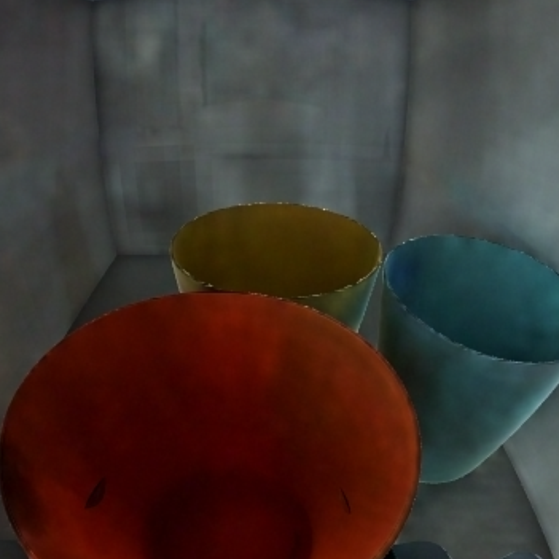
Operator: Aligning with the blue cup at (438,303). Lateral correction? Vertical correction?
Robot: 9.2 cm to the right / 5.1 cm up
Operator: Estimate how much forward motion is left before the fingertips draw level with the blue cup at (438,303).
Robot: 5.3 cm
